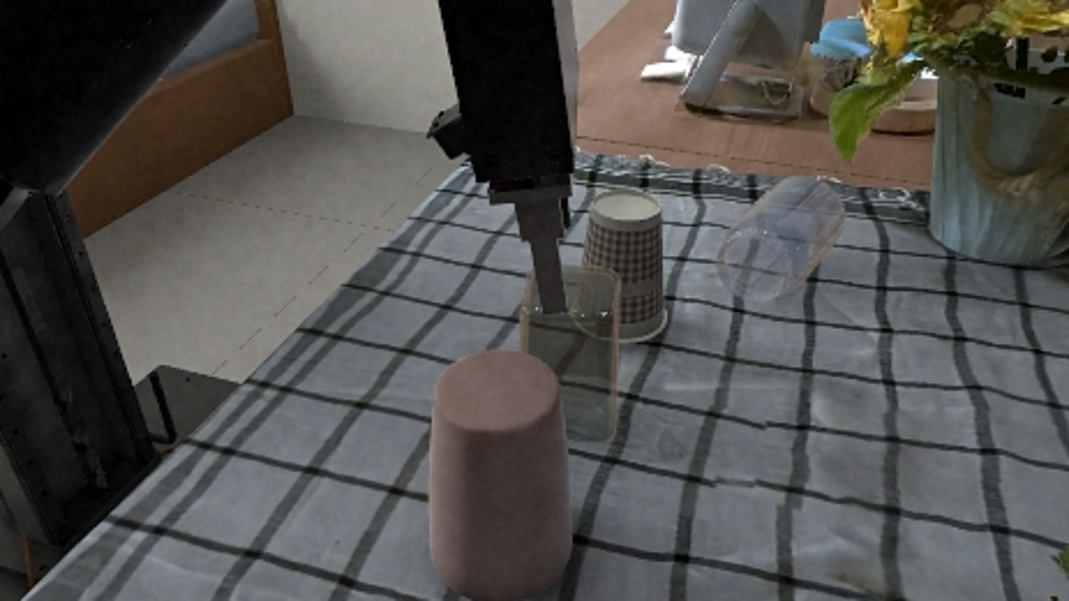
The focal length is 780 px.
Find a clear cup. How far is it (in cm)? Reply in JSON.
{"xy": [802, 220], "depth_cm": 59.3}
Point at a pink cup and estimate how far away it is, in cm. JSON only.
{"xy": [490, 516], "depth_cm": 35.5}
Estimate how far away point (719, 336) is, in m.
0.575
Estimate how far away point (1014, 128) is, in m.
0.595
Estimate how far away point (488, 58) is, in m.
0.307
